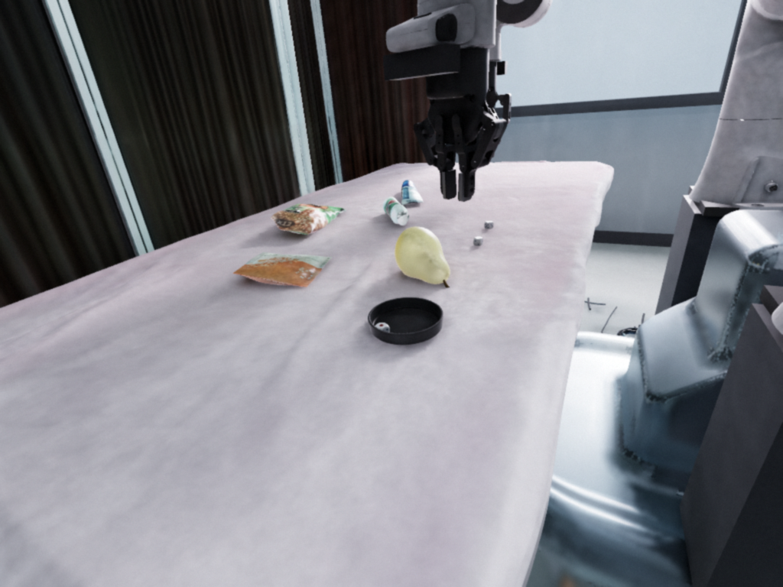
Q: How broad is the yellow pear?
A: ~7.4 centimetres
